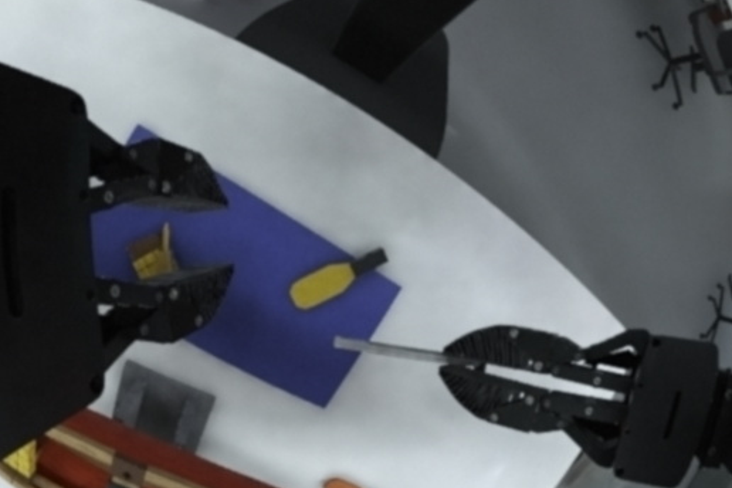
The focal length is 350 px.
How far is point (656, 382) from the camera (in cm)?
11.4
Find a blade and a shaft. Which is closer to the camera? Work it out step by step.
Blade: pixel (332, 283), depth: about 27.5 cm
Shaft: pixel (395, 352), depth: about 22.1 cm
Depths: 22.1 < 27.5
Closer to the camera: shaft
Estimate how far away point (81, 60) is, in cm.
20.5
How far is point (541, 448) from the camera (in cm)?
39.2
